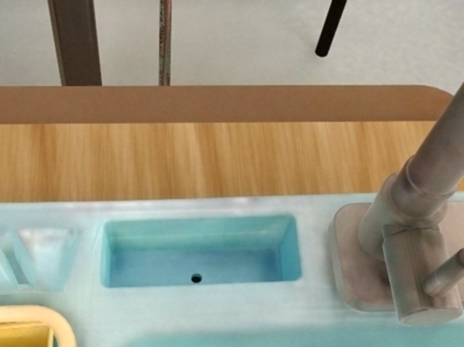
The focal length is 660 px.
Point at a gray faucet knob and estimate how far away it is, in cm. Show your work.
Position in the image: (412, 278)
Opposite edges: (419, 227), (438, 324)
Size in the image = √((438 - 419)² + (324 - 227)²) = 99 px
Actual size ≈ 4.0 cm
Distance from the camera = focal length · actual size / size in the image = 660 · 4.0 / 99 = 26.7 cm
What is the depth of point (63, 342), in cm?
28.2
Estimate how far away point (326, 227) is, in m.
0.33
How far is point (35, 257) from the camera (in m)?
0.29
